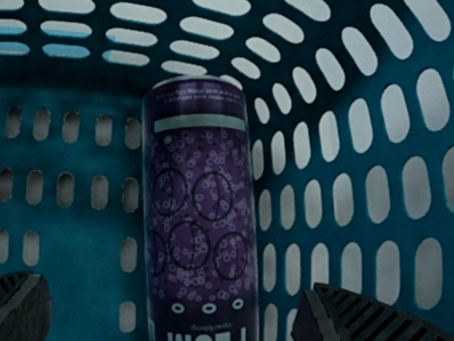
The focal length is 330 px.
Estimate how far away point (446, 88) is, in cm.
9.0
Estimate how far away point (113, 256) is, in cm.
17.7
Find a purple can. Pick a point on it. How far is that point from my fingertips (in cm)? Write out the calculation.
Where the fingertips would meet: pixel (165, 309), depth ≈ 9.9 cm
Purple can: pixel (189, 250), depth ≈ 13.7 cm
Ahead = object depth − fingertip depth = 13.7 − 9.9 = 3.8 cm
Right of the fingertips ≈ 0.9 cm
Down from the fingertips ≈ -0.8 cm
Straight-line distance = √(ahead² + right² + down²) = √(3.8² + 0.9² + (-0.8)²) = 4.0 cm
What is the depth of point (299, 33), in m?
0.265
